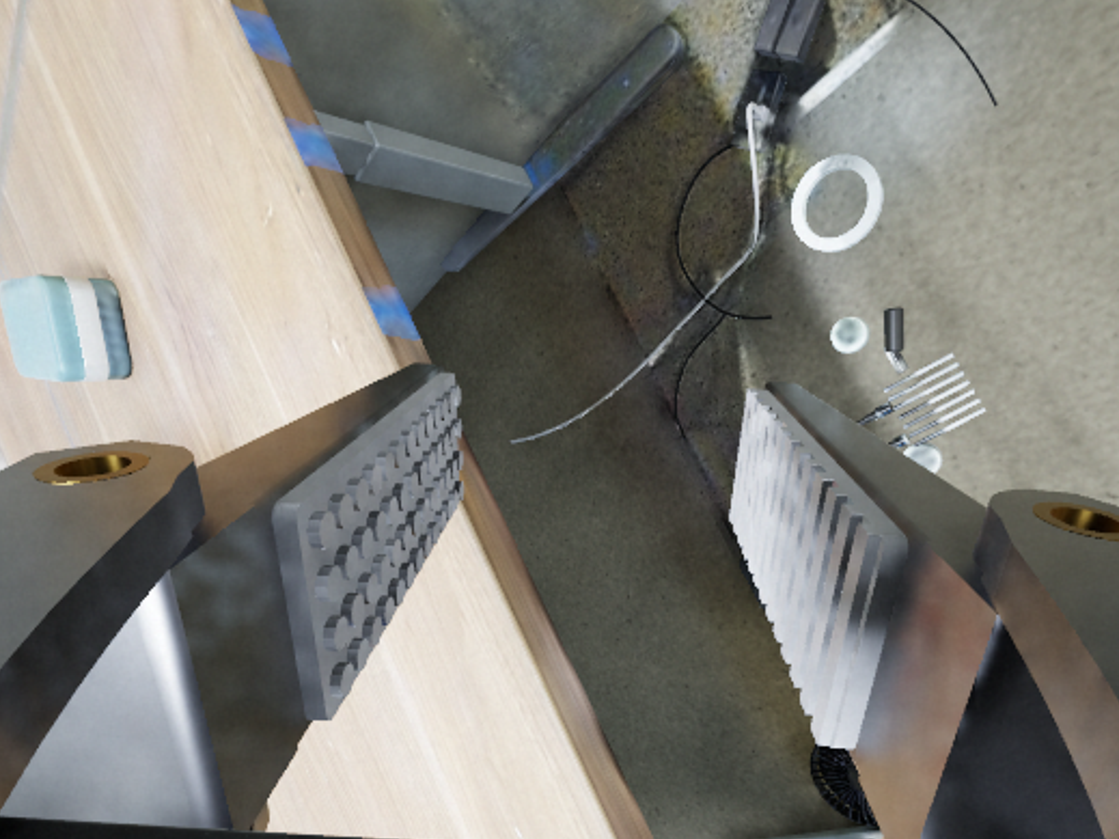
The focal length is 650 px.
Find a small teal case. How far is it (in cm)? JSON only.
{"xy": [54, 333], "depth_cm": 46.4}
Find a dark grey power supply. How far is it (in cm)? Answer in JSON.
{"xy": [783, 22], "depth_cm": 94.1}
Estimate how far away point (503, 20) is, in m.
0.941
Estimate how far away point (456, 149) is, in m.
1.121
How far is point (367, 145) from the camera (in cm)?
97.8
